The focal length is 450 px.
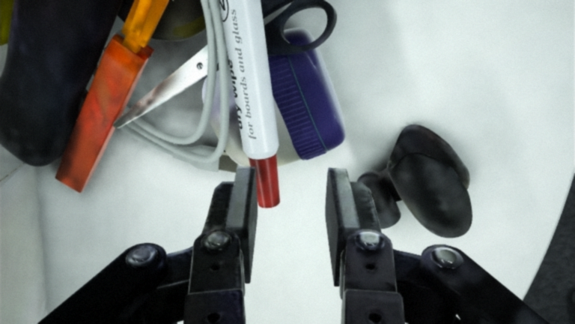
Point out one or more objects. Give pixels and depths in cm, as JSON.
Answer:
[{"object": "coiled white cable", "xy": [213, 158], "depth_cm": 26.3}, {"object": "white marker", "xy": [255, 69], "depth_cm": 21.4}, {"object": "black clip", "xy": [444, 205], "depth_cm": 26.1}]

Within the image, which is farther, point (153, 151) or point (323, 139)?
point (153, 151)

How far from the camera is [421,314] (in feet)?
0.381

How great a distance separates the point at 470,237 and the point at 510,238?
1.06 inches

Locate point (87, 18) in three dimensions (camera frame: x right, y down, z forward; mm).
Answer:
(-96, -69, 218)

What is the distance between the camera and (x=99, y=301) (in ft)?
0.331

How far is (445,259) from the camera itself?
0.366 ft

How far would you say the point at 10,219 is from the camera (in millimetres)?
308

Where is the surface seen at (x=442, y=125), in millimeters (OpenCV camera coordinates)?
(97, -23, 283)

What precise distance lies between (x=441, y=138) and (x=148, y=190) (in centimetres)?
20.4

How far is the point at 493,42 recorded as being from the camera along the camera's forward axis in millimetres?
256

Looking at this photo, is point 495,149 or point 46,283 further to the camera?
point 46,283

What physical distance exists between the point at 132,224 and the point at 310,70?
0.644 ft

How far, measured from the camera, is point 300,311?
373 mm

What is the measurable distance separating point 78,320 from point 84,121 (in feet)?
0.668

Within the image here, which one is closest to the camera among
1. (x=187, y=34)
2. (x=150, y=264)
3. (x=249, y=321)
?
(x=150, y=264)

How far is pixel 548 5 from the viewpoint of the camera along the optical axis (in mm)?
244

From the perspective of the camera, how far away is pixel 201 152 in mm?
297
